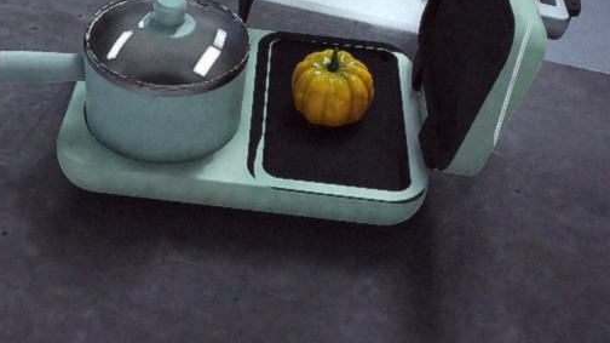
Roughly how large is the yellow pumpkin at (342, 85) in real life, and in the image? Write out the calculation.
Physical size ≈ 8.2 cm
Opposite edges: (293, 96), (372, 79)
Apparent size = √((372 - 293)² + (96 - 79)²) = 81 px
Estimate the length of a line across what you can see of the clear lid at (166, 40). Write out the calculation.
Physical size ≈ 15.5 cm
Opposite edges: (86, 40), (250, 40)
Apparent size = 250 - 86 = 164 px
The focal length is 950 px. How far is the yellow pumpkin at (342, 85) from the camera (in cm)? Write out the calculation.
Distance = focal length × physical size / apparent size = 950 × 8.2 / 81 = 96.2 cm
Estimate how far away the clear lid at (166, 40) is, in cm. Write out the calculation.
Distance = focal length × physical size / apparent size = 950 × 15.5 / 164 = 89.8 cm
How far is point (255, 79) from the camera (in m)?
1.005
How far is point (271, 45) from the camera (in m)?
1.062
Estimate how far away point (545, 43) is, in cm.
77.3
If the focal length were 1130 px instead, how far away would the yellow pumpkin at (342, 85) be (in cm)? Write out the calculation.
Distance = focal length × physical size / apparent size = 1130 × 8.2 / 81 = 114.4 cm
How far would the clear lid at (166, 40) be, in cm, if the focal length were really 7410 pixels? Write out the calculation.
Distance = focal length × physical size / apparent size = 7410 × 15.5 / 164 = 700.3 cm
